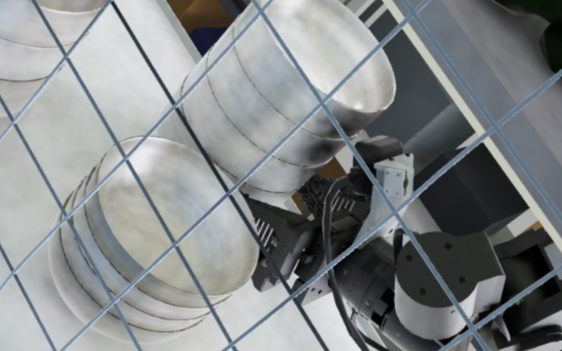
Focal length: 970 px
### depth from camera for the spot at <16, 14>
62.1 centimetres

### Does the spot at <313, 286> fall at a range of less than 180 centimetres from the camera? Write 1 for yes and 0 for no.
1

### Give me the direct distance from the spot at <146, 252> to the spot at <313, 286>.
14.2 centimetres

### Which is further into the scene, the spot at <146, 252> or the spot at <380, 89>?
the spot at <380, 89>

### What distance separates the spot at <537, 238> from the camera?
71.5 centimetres

### how far is the spot at <380, 89> from the spot at <16, 14> in real life
29.6 centimetres

